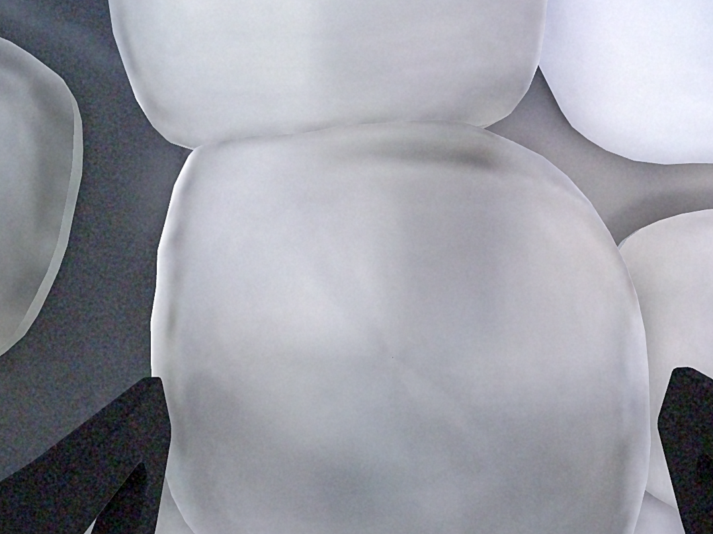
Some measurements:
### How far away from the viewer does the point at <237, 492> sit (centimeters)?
12.9

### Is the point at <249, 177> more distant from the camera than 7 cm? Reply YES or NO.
YES

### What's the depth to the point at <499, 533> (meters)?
0.123

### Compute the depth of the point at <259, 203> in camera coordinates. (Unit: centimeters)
13.3

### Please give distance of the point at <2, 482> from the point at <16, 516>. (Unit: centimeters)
0.9

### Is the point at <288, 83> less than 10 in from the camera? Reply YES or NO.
YES

